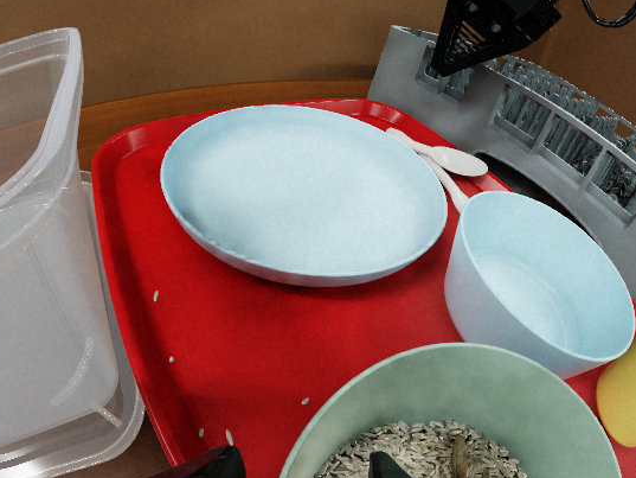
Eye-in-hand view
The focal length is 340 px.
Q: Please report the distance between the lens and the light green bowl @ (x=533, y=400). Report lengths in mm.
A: Approximately 102 millimeters.
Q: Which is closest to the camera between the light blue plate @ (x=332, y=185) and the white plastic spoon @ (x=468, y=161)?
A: The light blue plate.
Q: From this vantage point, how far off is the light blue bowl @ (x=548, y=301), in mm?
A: Approximately 188 millimeters.
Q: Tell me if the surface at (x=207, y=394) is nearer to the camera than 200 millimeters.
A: Yep.
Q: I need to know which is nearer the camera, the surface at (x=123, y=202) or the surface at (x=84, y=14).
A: The surface at (x=123, y=202).
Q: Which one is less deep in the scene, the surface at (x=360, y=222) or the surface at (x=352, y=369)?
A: The surface at (x=352, y=369).
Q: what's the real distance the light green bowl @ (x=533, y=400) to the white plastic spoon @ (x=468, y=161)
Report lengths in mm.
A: Approximately 235 millimeters.
